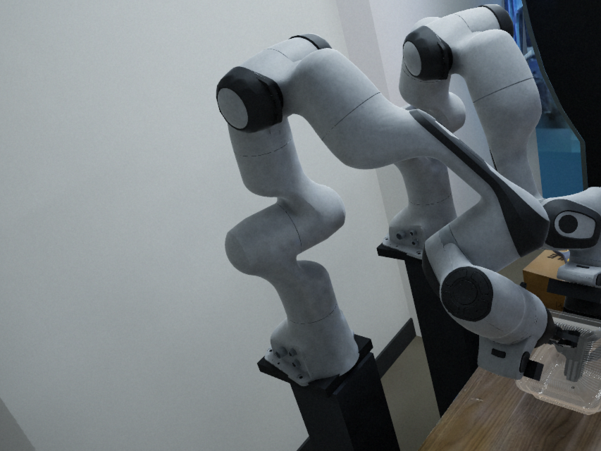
Distance of the surface at (x=593, y=300) from the lens?
105.1 centimeters

Distance, the surface at (x=290, y=113) to the surface at (x=593, y=300)?
60.3 centimeters

Which object lies further away from the lens, the surface at (x=358, y=398) or the surface at (x=414, y=382)?
the surface at (x=414, y=382)

Q: distance between the surface at (x=327, y=208) and the surface at (x=474, y=275)?
43.0 centimeters

The surface at (x=474, y=275) vs the surface at (x=290, y=113): is the first one farther from the camera? (yes/no)
no

Does the surface at (x=327, y=208) fall at a range of less than 70 centimeters from the camera? (yes/no)
no

the camera and the surface at (x=432, y=25) less than 200 centimeters apart? (yes/no)
yes

